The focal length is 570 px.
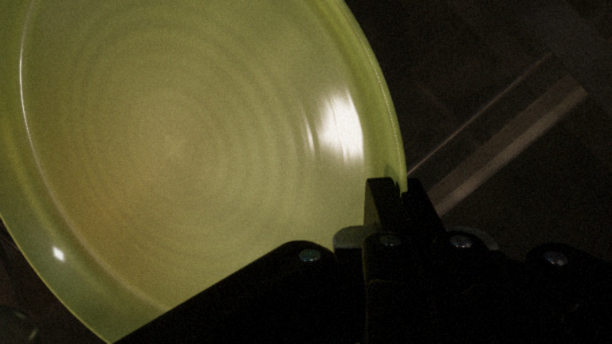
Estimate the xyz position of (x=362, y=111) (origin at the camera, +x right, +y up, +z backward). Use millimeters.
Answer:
(17, 18, -172)

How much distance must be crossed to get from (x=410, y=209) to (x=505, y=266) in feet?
0.09

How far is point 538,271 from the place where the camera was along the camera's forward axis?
116mm

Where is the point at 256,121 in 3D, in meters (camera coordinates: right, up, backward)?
(-0.017, 0.017, -0.190)

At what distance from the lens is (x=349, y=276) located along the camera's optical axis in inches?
4.83

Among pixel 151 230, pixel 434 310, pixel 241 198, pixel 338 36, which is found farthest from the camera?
pixel 151 230

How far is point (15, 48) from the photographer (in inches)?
8.95

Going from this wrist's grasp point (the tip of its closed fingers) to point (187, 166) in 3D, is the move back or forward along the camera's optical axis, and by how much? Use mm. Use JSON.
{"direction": "forward", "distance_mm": 40}

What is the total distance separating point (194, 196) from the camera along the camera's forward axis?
0.21 meters

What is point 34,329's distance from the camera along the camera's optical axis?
1.199 feet

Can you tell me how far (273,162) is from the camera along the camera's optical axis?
193 mm

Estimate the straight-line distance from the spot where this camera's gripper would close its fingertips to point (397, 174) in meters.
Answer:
0.01

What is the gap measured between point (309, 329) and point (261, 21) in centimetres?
9.8

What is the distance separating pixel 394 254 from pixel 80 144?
0.16 metres

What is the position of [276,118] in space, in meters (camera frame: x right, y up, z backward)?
(-0.010, 0.018, -0.186)

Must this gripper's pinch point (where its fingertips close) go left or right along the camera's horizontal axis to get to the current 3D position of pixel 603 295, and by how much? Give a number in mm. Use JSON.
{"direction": "right", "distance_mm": 32}

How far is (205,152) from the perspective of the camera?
20.5 cm

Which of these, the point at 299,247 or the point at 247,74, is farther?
the point at 247,74

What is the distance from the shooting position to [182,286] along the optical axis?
0.773 feet

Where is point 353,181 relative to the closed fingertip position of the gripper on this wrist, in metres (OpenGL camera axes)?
(-0.010, 0.007, -0.011)

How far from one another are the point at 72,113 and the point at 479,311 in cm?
18.5

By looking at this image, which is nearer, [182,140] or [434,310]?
[434,310]

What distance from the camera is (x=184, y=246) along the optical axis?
0.744 feet

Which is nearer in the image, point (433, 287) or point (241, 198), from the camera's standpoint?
point (433, 287)

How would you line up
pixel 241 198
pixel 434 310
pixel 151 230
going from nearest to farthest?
1. pixel 434 310
2. pixel 241 198
3. pixel 151 230

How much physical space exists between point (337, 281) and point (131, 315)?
0.516 feet

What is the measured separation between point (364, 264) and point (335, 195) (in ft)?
0.23
